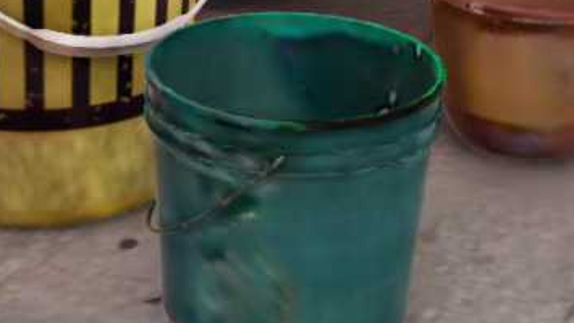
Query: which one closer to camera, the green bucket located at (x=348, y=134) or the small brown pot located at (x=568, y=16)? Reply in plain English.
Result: The nearer one is the green bucket.
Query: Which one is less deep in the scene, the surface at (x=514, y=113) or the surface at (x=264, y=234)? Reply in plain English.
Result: Going with the surface at (x=264, y=234).
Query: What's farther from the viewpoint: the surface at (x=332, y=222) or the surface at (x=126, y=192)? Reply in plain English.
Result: The more distant is the surface at (x=126, y=192).
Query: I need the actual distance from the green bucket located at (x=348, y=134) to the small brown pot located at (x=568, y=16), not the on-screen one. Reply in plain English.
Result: Roughly 0.37 metres in a straight line.
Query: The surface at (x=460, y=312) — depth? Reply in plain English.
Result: It's roughly 1.42 metres from the lens.
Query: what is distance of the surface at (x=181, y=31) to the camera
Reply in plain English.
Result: About 1.40 metres.
